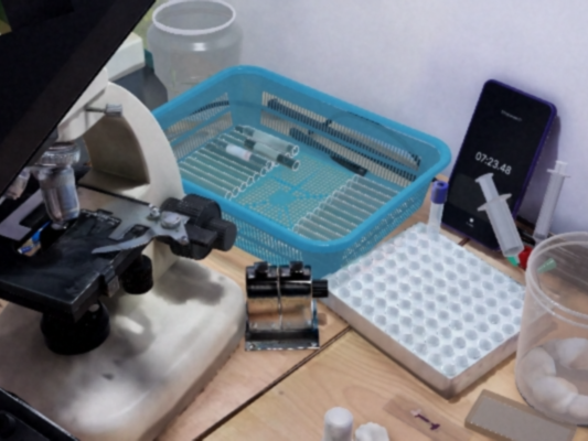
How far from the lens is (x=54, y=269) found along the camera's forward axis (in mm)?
785

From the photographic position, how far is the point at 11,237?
813 mm

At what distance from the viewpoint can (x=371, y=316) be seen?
980mm

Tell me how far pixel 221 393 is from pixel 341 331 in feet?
0.434

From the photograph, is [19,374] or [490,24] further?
[490,24]

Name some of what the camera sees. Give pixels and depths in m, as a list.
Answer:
- blue plastic basket (318, 254): 1.001 m
- white tube tray (444, 310): 0.986 m
- shiny metal cylinder (268, 316): 0.975 m
- labelled test tube (278, 142): 1.206 m
- clear jar (562, 357): 0.863 m

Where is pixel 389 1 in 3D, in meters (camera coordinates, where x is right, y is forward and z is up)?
(0.101, 1.135, 0.230)

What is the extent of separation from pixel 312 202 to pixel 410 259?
0.154m

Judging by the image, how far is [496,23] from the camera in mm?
1049

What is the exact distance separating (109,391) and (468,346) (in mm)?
315

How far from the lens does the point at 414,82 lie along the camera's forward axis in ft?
3.812

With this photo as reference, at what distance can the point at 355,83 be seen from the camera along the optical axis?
4.027 feet

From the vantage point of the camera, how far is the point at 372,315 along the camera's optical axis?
0.982 meters

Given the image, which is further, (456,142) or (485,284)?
(456,142)

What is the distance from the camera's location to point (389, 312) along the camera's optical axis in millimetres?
992

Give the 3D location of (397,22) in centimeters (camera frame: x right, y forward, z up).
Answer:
(11.0, 114.0, 20.9)

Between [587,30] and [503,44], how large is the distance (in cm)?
9.7

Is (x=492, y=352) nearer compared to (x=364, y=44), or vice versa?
(x=492, y=352)
